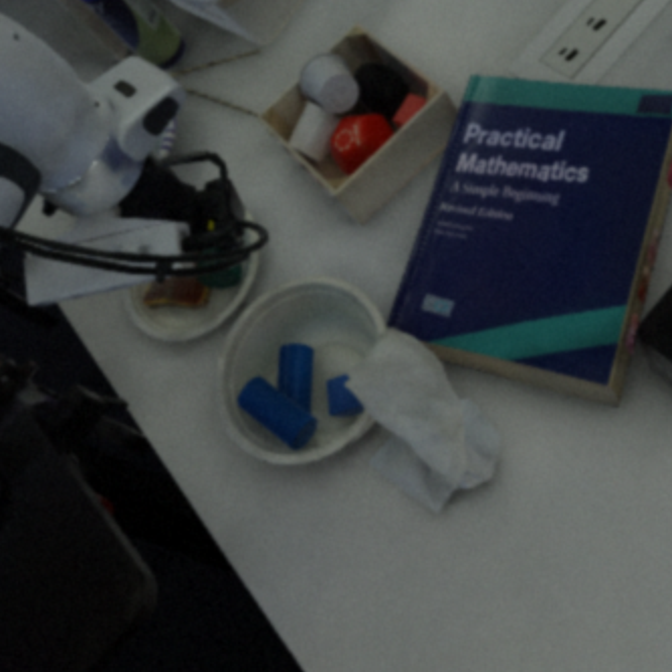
- Tell me if the blue book located at <523, 166> is farther away than the surface at <202, 103>.
= no
- Tell me if the surface at <491, 549> is farther away than the plate located at <166, 325>.
= no
- Tell me if the surface at <239, 168> is farther away than the surface at <572, 560>.
= yes
- Tell me if the surface at <160, 309> is farther away than the surface at <196, 602>.
= no
